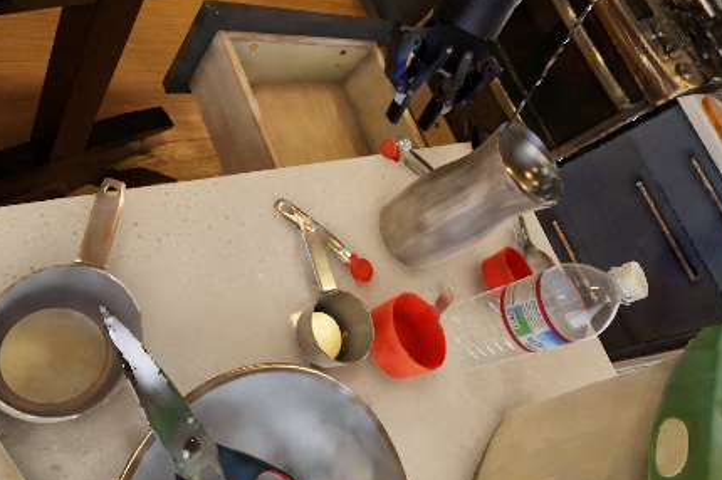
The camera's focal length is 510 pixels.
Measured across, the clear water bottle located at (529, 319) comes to 6.0 cm.
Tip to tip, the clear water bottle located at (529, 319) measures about 15.0 cm.
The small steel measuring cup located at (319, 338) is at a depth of 43.6 cm.
